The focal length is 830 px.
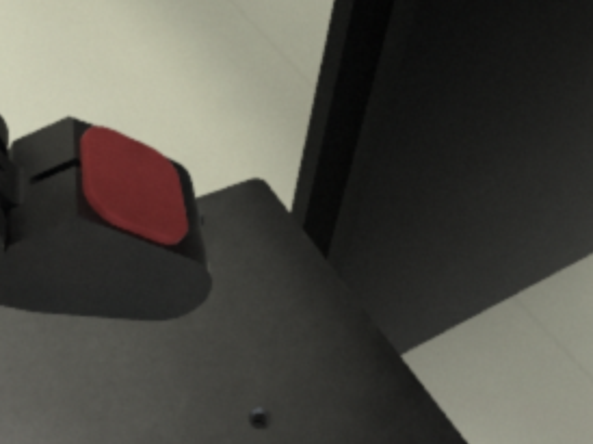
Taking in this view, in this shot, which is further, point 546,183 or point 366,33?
point 546,183

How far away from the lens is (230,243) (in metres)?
0.550

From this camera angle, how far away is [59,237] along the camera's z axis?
0.195 metres

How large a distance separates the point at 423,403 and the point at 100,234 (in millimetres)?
334

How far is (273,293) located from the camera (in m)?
0.529

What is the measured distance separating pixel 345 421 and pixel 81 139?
0.308 metres

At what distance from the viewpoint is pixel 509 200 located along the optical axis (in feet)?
2.855

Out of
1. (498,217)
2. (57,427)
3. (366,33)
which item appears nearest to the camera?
(57,427)

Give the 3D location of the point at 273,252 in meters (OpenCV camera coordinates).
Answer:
(-0.015, 0.019, 0.551)

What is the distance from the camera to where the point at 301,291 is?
53.3 cm

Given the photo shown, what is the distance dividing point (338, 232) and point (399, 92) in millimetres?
173

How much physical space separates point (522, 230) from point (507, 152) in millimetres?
186

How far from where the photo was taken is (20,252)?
0.641 ft

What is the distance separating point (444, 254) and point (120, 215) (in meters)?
0.701

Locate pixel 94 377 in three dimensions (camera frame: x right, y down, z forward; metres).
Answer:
(-0.112, 0.085, 0.472)

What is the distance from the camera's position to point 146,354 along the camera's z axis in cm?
48.7

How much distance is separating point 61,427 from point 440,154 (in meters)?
0.400

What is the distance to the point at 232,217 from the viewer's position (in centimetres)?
56.6

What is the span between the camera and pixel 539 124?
0.787 m

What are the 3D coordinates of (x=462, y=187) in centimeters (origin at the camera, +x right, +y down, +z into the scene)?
(15.6, -3.4, 78.5)

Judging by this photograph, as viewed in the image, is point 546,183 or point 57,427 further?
point 546,183

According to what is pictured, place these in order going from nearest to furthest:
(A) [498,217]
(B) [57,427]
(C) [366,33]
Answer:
(B) [57,427]
(C) [366,33]
(A) [498,217]
